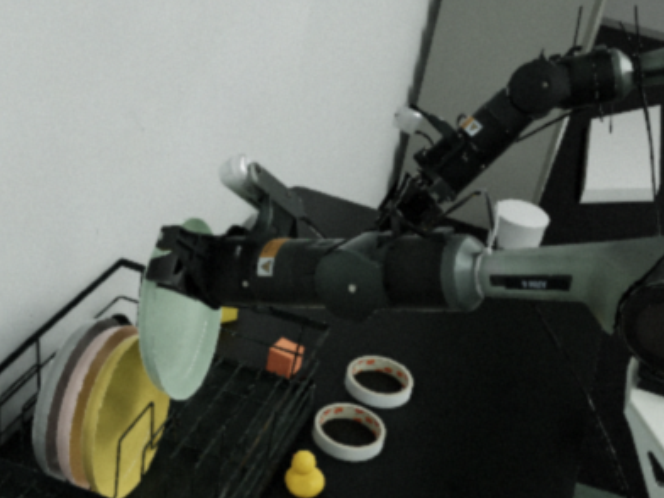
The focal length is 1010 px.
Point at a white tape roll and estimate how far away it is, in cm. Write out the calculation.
Location: (388, 398)
Edge pixels: (345, 375), (411, 388)
Apparent size = √((411 - 345)² + (388 - 375)²) = 67 px
True size ≈ 9.0 cm
Depth = focal length · true size / apparent size = 1010 · 9.0 / 67 = 135.7 cm
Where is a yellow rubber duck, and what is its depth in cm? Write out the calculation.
Location: (309, 485)
Edge pixels: (304, 450), (304, 497)
Apparent size = 497 - 450 = 47 px
True size ≈ 5.4 cm
Depth = focal length · true size / apparent size = 1010 · 5.4 / 47 = 116.0 cm
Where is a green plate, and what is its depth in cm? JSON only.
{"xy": [185, 349], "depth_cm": 105.6}
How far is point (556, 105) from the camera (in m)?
1.119
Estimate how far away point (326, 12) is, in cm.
193.7
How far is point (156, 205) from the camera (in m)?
1.397
